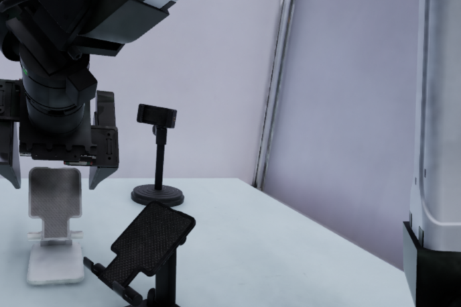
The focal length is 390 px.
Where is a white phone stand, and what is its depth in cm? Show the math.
Position in the image: (54, 261)
Edges: (55, 168), (55, 283)
Span in pixels = 283 - 168 = 115 px
Physical span ≈ 14.8 cm
Depth = focal length · physical span / span in pixels = 390 · 14.8 / 115 = 50.2 cm
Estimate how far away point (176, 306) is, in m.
0.40
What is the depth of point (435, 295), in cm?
24.4
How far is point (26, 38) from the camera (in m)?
0.32
